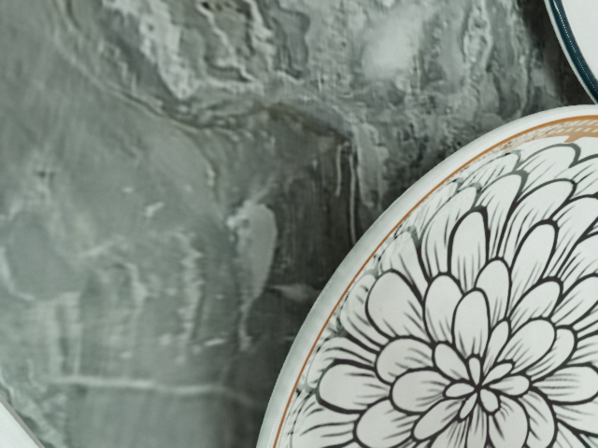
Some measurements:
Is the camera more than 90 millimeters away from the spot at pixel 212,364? yes
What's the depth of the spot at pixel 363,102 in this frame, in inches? 8.0 inches
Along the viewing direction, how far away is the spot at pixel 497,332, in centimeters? 23.8 centimeters
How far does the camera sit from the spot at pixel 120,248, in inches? 6.9 inches
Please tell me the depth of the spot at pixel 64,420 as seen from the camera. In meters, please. 0.178 meters
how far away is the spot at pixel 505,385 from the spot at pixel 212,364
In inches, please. 4.3 inches
